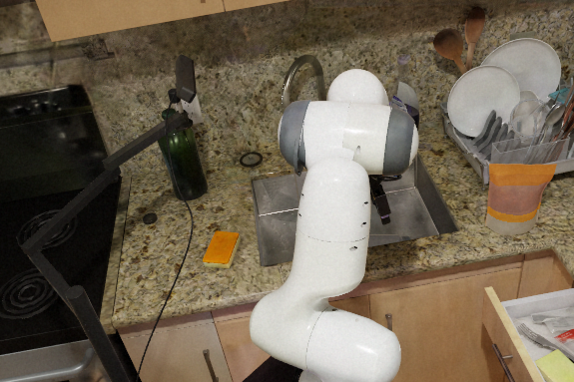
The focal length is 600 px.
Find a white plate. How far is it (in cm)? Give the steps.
Position in the image: (504, 91)
Edges: (448, 112), (518, 85)
Size in pixels = sqrt((518 - 448)**2 + (112 - 85)**2) = 75 px
True size ~ 20.9 cm
Depth = focal length * true size / size in pixels = 600 * 20.9 / 75 = 167.2 cm
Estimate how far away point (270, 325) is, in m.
0.956
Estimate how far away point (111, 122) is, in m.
1.816
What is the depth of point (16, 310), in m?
1.502
